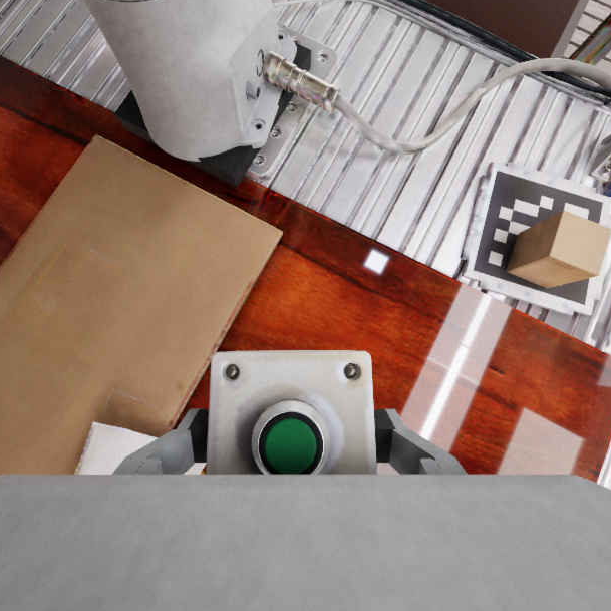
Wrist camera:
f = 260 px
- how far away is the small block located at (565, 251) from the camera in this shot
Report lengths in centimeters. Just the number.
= 29.8
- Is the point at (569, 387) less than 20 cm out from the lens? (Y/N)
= N.
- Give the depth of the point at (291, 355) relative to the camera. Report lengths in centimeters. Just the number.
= 11.3
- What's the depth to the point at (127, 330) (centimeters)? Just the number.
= 31.4
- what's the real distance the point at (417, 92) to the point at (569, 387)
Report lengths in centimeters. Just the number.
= 46.2
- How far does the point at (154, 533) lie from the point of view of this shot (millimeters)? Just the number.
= 61
